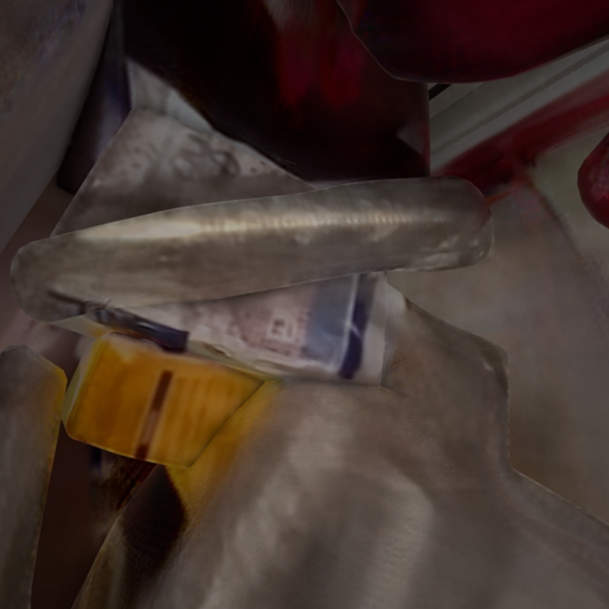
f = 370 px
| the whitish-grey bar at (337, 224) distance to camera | 32 cm |
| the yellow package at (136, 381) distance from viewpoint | 32 cm |
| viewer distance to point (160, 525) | 30 cm |
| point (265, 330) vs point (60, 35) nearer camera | point (60, 35) |
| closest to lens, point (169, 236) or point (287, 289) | point (169, 236) |
